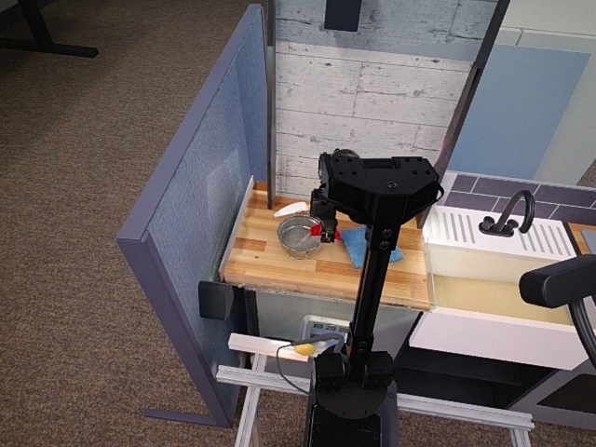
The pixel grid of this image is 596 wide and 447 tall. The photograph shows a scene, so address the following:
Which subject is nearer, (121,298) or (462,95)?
(462,95)

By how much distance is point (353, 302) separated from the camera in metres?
0.752

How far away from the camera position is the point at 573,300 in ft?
1.026

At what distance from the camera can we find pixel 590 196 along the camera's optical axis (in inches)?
32.51

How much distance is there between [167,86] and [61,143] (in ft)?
2.258

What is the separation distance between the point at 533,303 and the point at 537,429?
1029 mm

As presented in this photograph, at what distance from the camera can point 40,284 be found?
4.333ft

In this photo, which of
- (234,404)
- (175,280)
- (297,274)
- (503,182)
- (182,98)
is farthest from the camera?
(182,98)

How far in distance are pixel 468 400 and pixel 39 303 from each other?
135.8 centimetres

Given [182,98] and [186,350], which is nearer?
[186,350]

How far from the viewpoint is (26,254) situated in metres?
1.402

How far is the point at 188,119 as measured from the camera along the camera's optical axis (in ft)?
2.168

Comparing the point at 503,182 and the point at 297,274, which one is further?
the point at 503,182

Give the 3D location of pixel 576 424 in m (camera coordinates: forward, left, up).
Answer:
(1.042, -0.747, -0.537)

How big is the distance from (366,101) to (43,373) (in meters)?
1.156

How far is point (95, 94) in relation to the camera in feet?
7.084

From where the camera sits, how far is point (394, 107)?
0.701 meters

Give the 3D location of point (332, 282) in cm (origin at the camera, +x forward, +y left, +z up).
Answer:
(74.4, -6.7, -11.3)

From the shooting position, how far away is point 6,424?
3.372 feet

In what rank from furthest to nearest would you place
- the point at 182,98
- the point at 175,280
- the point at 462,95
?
the point at 182,98, the point at 462,95, the point at 175,280

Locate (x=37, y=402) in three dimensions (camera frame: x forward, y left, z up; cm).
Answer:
(106.7, 71.3, -49.1)

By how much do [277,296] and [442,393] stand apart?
25.42 inches

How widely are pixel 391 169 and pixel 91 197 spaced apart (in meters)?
1.571
